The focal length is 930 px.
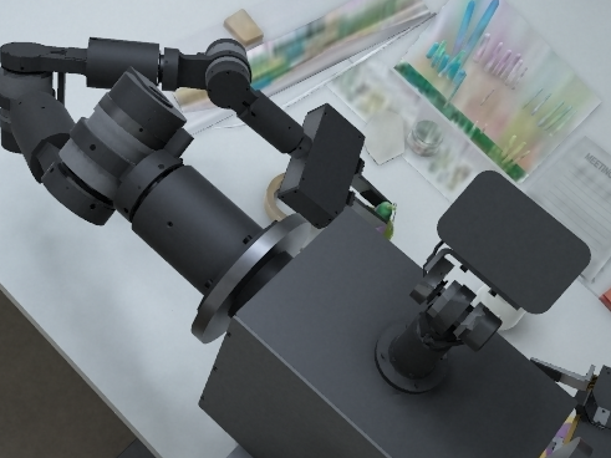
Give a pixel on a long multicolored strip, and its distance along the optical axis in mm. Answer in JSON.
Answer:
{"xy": [296, 16], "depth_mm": 1688}

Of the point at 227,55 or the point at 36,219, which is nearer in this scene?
the point at 227,55

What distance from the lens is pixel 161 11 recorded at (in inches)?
63.99

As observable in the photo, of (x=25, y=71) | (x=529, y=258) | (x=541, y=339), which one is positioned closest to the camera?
(x=529, y=258)

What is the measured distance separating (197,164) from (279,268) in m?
0.597

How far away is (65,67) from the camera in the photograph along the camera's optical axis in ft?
3.919

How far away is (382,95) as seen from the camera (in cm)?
164.3

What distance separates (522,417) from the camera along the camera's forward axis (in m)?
0.851

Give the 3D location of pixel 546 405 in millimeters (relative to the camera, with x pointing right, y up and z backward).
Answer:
(223, -162, -863)

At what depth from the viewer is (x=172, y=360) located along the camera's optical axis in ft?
4.320

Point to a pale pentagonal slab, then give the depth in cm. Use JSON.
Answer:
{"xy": [382, 137], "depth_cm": 159.0}

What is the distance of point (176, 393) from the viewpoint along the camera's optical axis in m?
1.294

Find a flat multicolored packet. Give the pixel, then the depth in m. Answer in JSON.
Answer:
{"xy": [514, 80], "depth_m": 1.723}

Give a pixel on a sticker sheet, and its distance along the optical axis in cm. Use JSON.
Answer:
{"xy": [363, 96], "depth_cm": 163.2}

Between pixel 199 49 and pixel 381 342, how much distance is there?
89.6 centimetres

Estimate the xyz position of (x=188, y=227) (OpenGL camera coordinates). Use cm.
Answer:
(-11.8, 0.2, -93.0)

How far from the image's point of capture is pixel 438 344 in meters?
0.766

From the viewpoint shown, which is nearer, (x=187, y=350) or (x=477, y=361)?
(x=477, y=361)

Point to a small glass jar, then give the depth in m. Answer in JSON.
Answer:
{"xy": [424, 144], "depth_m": 1.566}

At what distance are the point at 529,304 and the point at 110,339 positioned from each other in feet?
2.471

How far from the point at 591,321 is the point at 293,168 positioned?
0.583 m

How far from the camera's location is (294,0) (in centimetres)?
170.7
